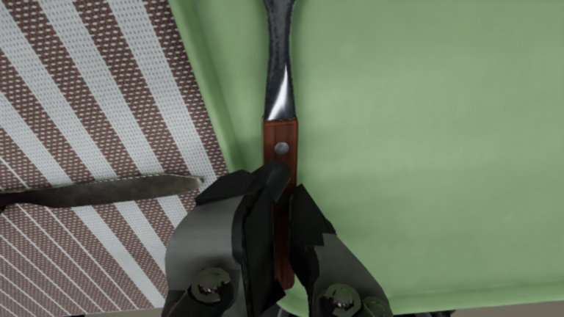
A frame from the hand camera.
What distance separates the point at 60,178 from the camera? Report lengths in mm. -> Roughly 150 millimetres
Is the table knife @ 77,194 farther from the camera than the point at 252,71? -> Yes
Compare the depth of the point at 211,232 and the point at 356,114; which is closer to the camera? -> The point at 211,232
